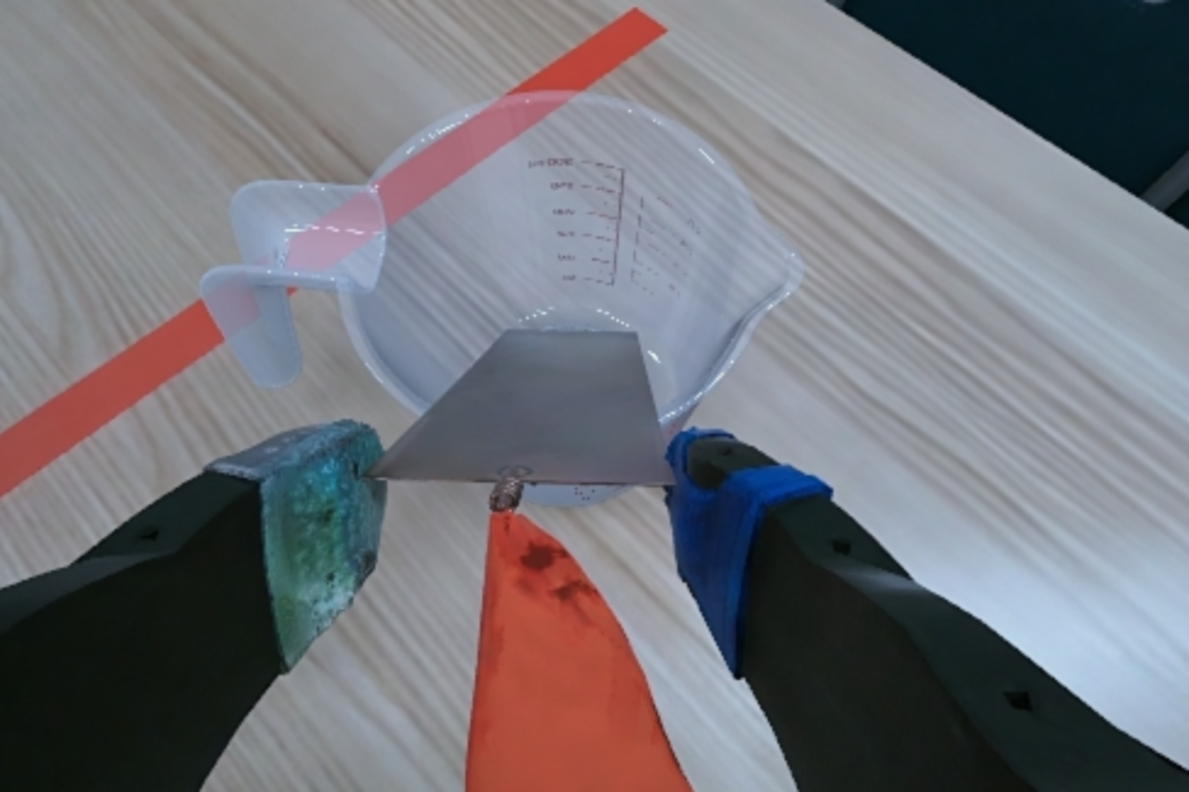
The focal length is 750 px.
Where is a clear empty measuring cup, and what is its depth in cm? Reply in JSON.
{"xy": [559, 196], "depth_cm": 21.2}
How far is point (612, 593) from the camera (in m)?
0.218
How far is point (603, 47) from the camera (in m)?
0.314
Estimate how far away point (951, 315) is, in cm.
26.0
